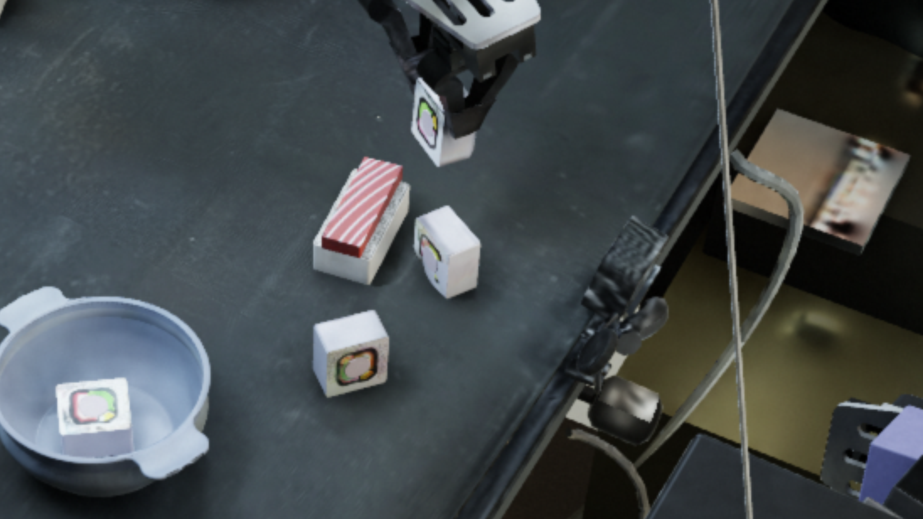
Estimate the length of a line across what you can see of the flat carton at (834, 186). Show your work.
Actual span ≈ 11.7 cm
Edge pixels: (749, 155), (885, 206)
Span in the image = sqrt((885 - 749)^2 + (206 - 155)^2) = 145 px
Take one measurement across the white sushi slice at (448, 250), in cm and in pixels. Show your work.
Actual span ≈ 5.1 cm
Edge pixels: (430, 212), (468, 289)
Span in the image = sqrt((468 - 430)^2 + (289 - 212)^2) = 86 px
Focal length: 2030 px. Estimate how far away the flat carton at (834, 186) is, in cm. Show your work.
Distance = focal length * actual span / span in the image = 2030 * 11.7 / 145 = 163.8 cm
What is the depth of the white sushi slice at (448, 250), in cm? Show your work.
Distance = focal length * actual span / span in the image = 2030 * 5.1 / 86 = 120.4 cm
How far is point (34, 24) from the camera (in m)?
1.357
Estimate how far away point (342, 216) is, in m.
1.202
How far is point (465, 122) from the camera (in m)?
1.132
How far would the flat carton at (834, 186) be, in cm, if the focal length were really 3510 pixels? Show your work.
Distance = focal length * actual span / span in the image = 3510 * 11.7 / 145 = 283.2 cm
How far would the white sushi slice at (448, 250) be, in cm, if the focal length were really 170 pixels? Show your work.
Distance = focal length * actual span / span in the image = 170 * 5.1 / 86 = 10.1 cm
